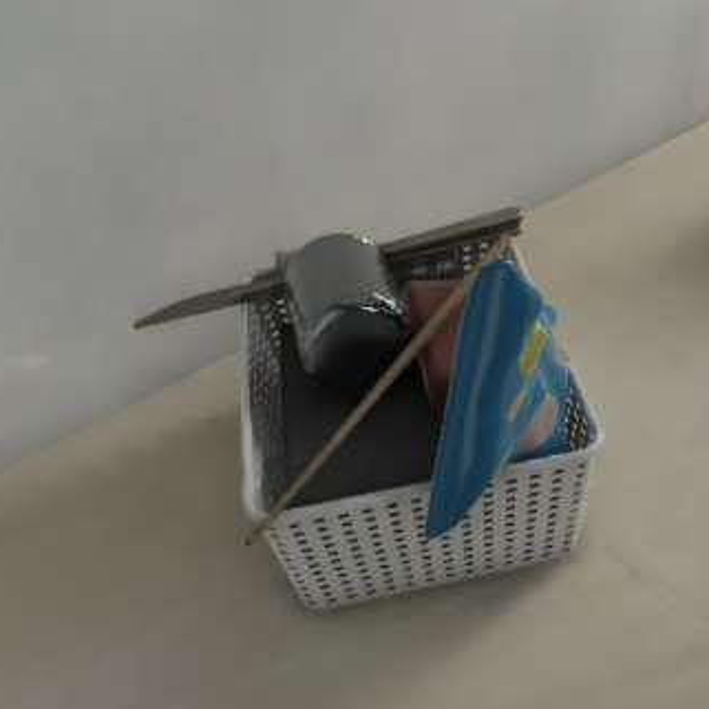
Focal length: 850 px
Estimate depth: the blue snack bag near (520, 358). I need it in cm.
Answer: 35.9
am i right that the small table knife near (464, 226) is further from camera than the wooden chopstick near (319, 458)
Answer: yes
How much further from the lens than the spot at pixel (493, 670) is the spot at pixel (617, 230)? I need it in cm.
Answer: 28.8
What's the z-distance of the white basket near (394, 586) from the camera? I need it in cm.
Answer: 45.2
how far is it the steel cup near (332, 327) to the wooden chopstick near (319, 458)
I need it in cm.
Answer: 7.5
